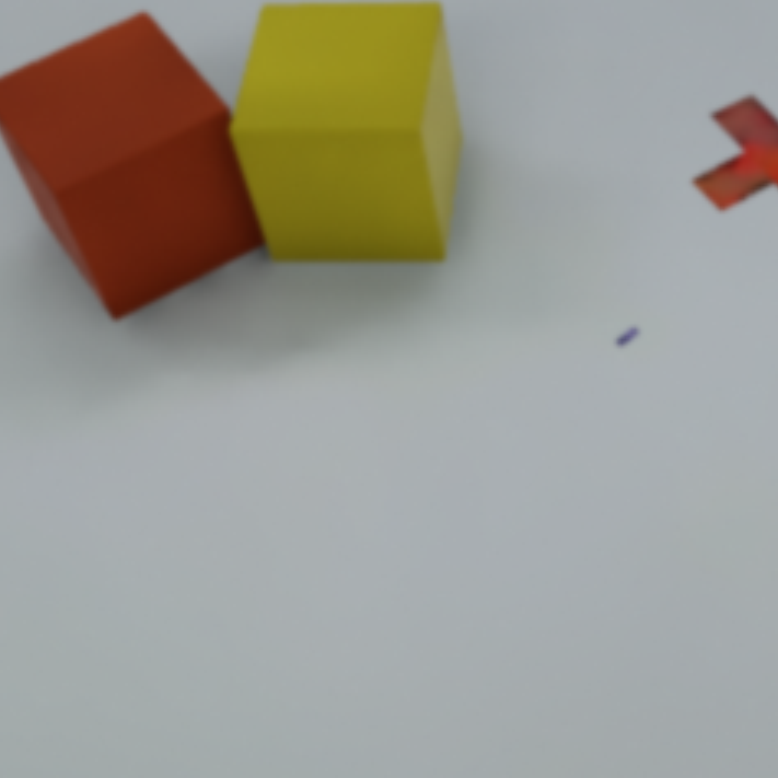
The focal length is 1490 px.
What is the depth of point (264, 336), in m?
0.407
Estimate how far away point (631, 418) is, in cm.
38.3
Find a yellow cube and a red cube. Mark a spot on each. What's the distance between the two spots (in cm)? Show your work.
Yellow cube: at (366, 139), depth: about 37.8 cm
Red cube: at (103, 129), depth: about 38.2 cm
Gap across the image: about 6.8 cm
Depth gap = 38.2 - 37.8 = 0.4 cm
Distance = sqrt(gap across the image^2 + depth gap^2) = sqrt(6.8^2 + 0.4^2) = 6.8 cm
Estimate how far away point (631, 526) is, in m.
0.365
